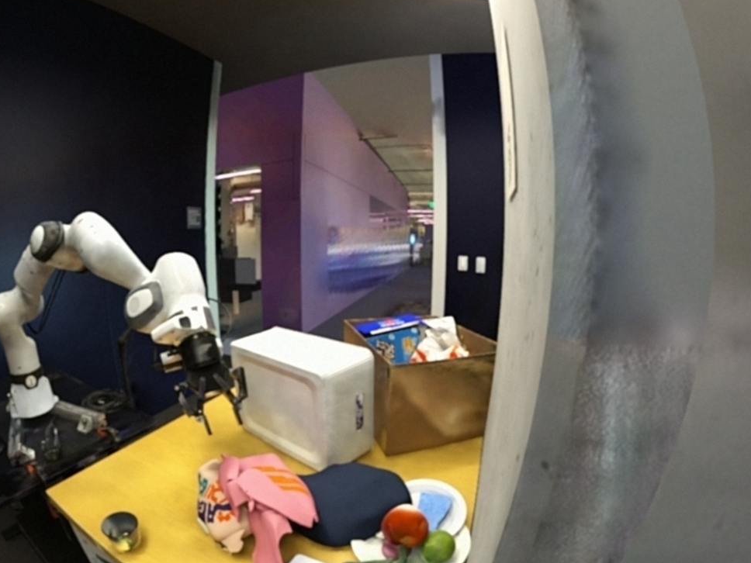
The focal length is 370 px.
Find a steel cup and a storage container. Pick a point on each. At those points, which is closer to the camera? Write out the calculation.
Steel cup: pixel (131, 538), depth ≈ 50.0 cm
Storage container: pixel (287, 397), depth ≈ 86.2 cm
Depths: 50.0 < 86.2
Answer: steel cup
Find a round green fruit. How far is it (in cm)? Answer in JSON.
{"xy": [437, 555], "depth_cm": 51.7}
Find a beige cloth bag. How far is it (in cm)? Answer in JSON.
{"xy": [208, 497], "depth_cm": 58.4}
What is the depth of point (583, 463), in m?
0.181
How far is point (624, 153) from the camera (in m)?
0.144
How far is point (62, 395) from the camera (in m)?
1.093
